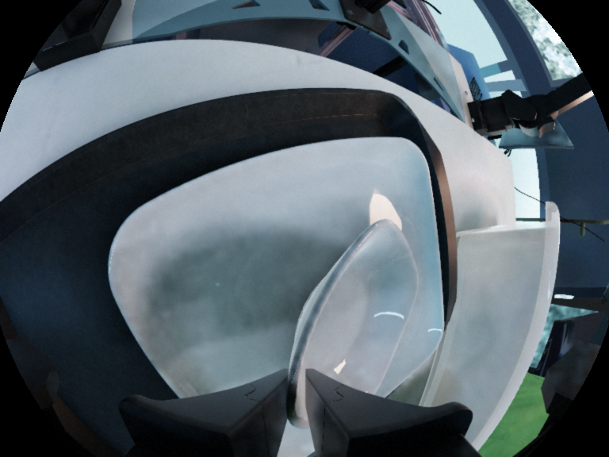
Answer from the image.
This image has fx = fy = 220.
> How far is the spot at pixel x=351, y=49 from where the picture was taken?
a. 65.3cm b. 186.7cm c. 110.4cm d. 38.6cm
c
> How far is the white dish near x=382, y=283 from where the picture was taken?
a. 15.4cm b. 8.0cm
a
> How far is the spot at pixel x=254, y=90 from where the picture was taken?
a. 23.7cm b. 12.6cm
b
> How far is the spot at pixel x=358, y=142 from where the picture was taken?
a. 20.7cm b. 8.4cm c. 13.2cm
c
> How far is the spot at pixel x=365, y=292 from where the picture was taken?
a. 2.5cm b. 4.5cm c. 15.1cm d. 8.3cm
c
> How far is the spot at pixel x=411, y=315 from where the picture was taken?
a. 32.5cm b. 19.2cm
b
